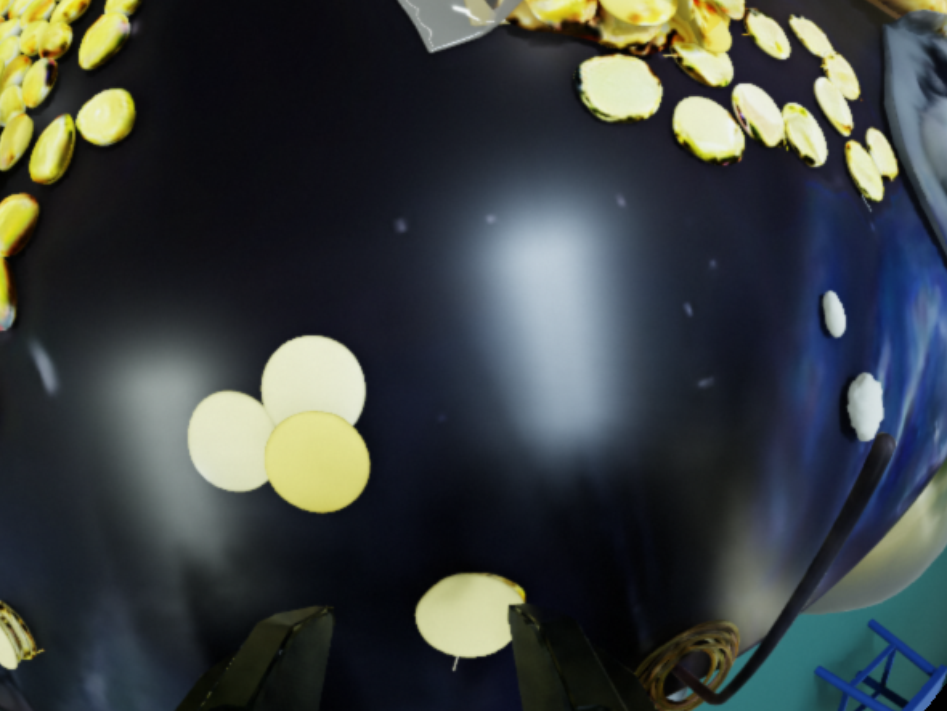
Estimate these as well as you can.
<question>How far past the fingertips, in the pointing direction, is pixel column 886, row 296? Roughly is fine.</question>
<answer>4 cm</answer>
<question>Distance and direction, both horizontal and vertical, from the gripper's aim to pixel column 886, row 296? Roughly is fine.</question>
<answer>23 cm right and 8 cm up</answer>
<question>Which way should you move, and how far in each direction, so you point directly at pixel column 48, row 52? Roughly is fine.</question>
<answer>19 cm left and 21 cm up</answer>
<question>Is the gripper going to be short of the stacked yellow rings at column 671, row 649 even after moving 6 cm in the direction it points? Reply YES or NO.</question>
<answer>NO</answer>
<question>In the end effector frame, what up/down move lines me up with the stacked yellow rings at column 671, row 649? Roughly is fine.</question>
<answer>5 cm down</answer>
<question>How much farther forward along the gripper's axis is pixel column 559, row 286 than the fingertips? Roughly is fine.</question>
<answer>3 cm</answer>
<question>Aligning with pixel column 559, row 286. Lateral correction? Vertical correction? Roughly is fine.</question>
<answer>4 cm right and 9 cm up</answer>
<question>What lateral offset do the fingertips have to make up to be aligned with the stacked yellow rings at column 671, row 649? Roughly is fine.</question>
<answer>9 cm right</answer>
